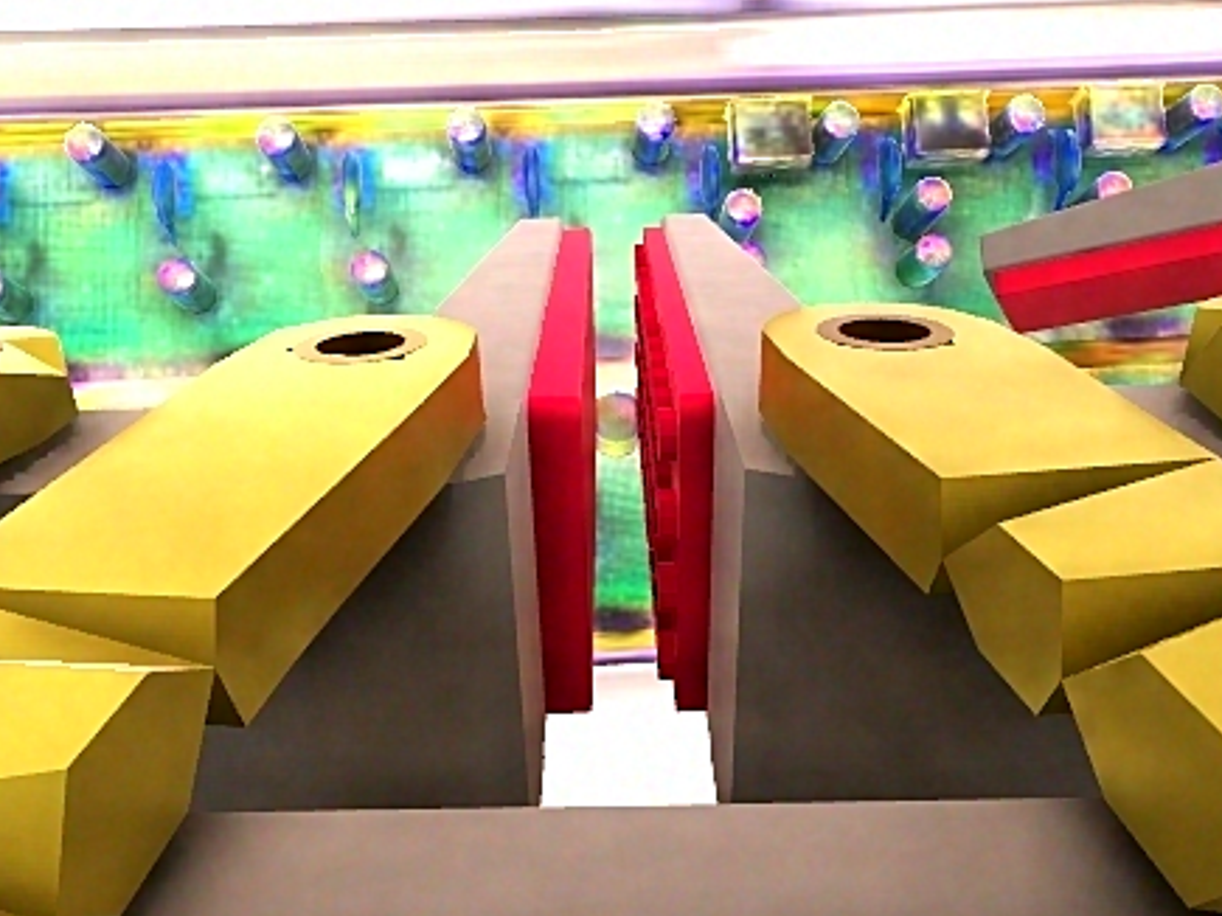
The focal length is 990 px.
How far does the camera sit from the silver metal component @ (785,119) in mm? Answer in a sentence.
The silver metal component @ (785,119) sits 164 mm from the camera.
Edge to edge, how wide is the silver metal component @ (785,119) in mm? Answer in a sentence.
The silver metal component @ (785,119) is roughly 14 mm across.
